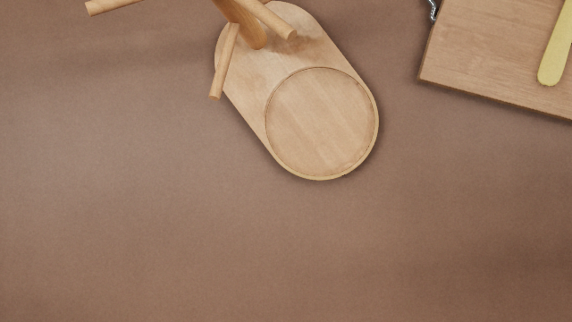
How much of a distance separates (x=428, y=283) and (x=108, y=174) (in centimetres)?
38.8

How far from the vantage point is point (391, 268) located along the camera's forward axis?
0.582 m

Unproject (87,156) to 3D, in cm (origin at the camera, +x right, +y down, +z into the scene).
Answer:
(-23.3, -0.6, 60.3)

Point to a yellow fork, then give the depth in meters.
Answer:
(548, 77), 0.543 meters

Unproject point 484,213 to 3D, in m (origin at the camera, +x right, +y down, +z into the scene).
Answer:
(0.221, 0.058, 0.574)

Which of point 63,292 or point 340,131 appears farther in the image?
point 63,292

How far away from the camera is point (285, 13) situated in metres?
0.566

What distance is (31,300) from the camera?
24.08 inches

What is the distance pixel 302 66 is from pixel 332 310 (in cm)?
27.8

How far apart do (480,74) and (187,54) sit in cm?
32.6

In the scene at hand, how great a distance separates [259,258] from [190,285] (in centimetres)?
8.7

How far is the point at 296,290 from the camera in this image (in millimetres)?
590

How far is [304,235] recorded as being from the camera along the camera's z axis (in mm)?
588

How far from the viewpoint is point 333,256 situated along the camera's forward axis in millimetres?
586

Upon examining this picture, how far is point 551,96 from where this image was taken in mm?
549

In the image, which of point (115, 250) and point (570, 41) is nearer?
point (570, 41)

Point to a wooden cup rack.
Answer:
[275, 95]

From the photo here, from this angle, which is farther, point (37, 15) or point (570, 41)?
point (37, 15)

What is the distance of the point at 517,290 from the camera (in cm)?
57.3
